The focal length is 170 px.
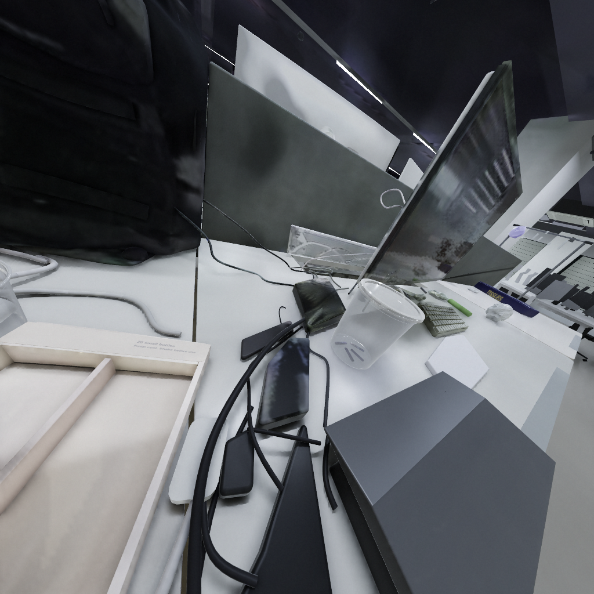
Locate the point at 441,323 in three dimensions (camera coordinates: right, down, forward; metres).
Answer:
(0.481, 0.090, 0.576)

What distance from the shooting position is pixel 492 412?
27.0cm

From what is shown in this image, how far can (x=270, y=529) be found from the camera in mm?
135

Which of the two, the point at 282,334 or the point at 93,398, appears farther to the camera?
the point at 282,334

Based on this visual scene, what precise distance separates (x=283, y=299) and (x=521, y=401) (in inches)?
24.41

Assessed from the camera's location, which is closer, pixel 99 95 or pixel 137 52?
pixel 137 52

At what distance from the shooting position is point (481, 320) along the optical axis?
87.5 cm

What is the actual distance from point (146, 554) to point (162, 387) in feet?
0.390

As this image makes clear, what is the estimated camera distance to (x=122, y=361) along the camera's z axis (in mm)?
190

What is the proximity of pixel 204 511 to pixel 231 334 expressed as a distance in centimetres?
19.3

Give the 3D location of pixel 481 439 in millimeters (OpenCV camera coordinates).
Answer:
(237, 183, 222)

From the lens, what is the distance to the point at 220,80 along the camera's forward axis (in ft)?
1.362

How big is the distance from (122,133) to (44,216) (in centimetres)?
18.9

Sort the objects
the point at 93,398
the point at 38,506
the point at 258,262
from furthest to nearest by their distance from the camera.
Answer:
the point at 258,262 > the point at 93,398 > the point at 38,506

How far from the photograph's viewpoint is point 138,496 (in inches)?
5.31

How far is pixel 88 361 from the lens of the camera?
7.29 inches

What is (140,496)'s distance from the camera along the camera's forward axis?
135mm
